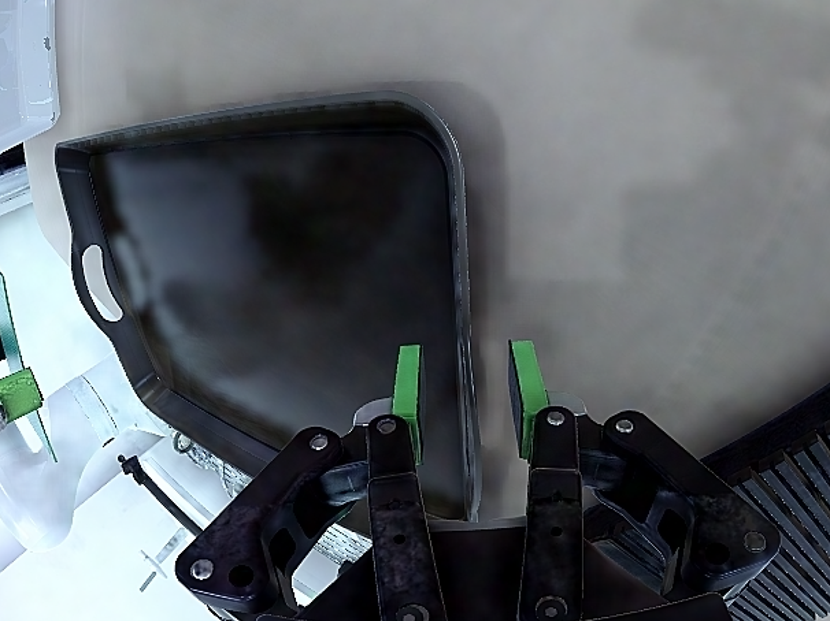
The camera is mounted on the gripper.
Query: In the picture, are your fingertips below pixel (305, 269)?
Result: yes
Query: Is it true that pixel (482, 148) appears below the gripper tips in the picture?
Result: no
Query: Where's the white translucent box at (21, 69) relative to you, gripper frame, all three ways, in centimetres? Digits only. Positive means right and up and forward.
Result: (-38.6, 15.4, 16.0)
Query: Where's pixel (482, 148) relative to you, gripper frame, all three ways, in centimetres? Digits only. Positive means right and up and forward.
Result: (0.6, 7.3, 3.2)
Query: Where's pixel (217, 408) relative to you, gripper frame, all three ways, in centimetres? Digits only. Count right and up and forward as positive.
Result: (-21.3, -16.3, 13.5)
